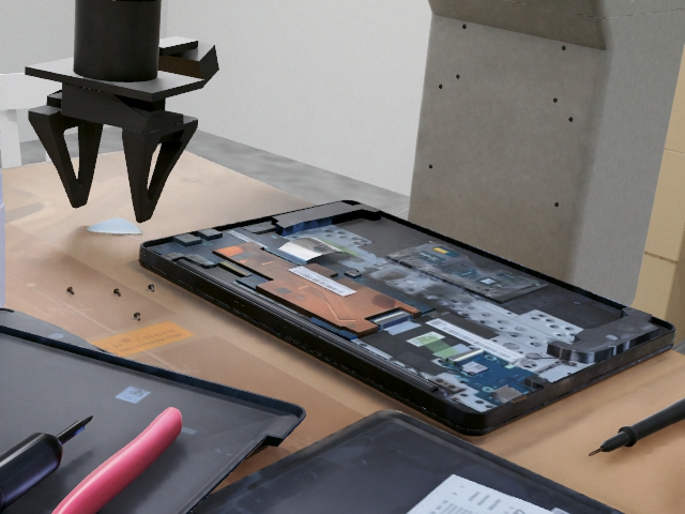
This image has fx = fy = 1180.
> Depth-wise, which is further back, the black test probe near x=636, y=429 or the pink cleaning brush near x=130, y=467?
The black test probe, I'd say.
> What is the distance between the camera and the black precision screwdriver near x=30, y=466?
Depth: 0.476 m.
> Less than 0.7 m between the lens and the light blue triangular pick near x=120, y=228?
no
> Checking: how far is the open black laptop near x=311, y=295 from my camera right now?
The open black laptop near x=311, y=295 sits about 0.721 m away.
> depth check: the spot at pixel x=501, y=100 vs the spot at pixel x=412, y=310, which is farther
The spot at pixel x=501, y=100 is the farther one.
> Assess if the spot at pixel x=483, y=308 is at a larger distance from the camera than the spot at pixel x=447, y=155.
no
